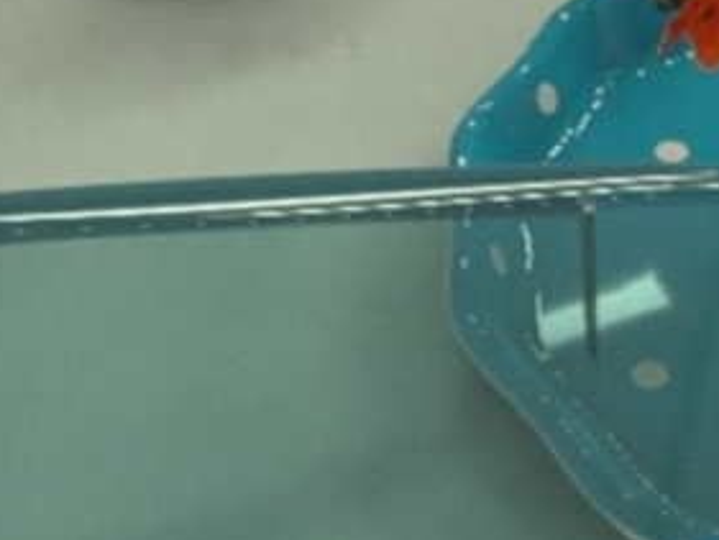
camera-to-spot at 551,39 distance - 376 mm
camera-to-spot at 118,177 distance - 395 mm
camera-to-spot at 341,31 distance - 428 mm
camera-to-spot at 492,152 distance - 359 mm
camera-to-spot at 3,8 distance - 446 mm
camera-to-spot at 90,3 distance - 445 mm
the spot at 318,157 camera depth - 394 mm
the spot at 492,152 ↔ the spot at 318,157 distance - 51 mm
